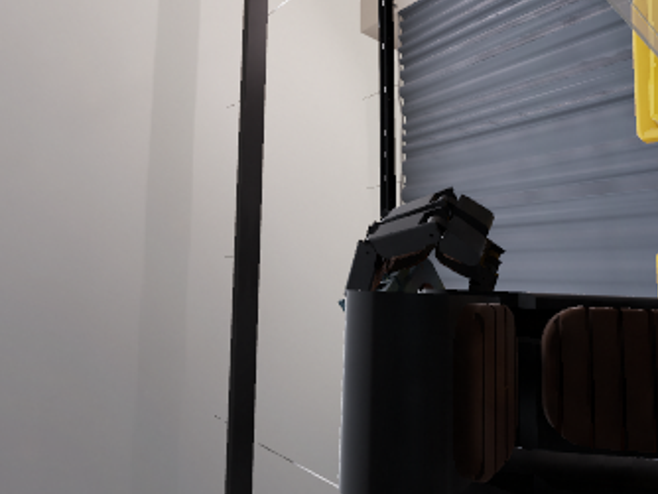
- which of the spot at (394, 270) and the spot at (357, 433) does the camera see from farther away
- the spot at (394, 270)
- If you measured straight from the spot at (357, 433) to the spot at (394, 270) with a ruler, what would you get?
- 32cm
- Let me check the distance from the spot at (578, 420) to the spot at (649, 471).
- 2cm
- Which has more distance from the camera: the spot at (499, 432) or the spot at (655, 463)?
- the spot at (655, 463)
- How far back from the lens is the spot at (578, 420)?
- 6cm
